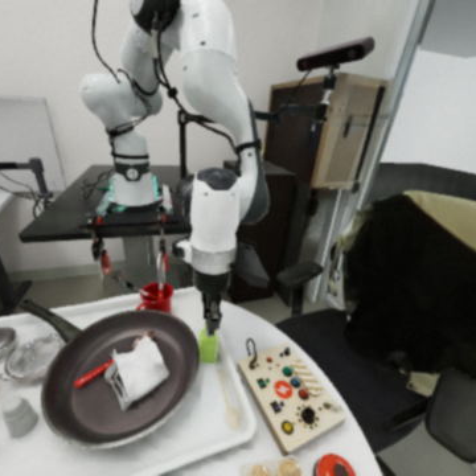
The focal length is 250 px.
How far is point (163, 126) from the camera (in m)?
1.730
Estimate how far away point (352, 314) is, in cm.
107.1
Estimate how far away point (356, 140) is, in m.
1.342
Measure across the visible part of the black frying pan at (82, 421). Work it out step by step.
Physical span: about 29.3 cm
Opposite edges: (98, 448), (110, 316)
Apparent span = sqrt((110 - 98)^2 + (448 - 316)^2) = 133 px
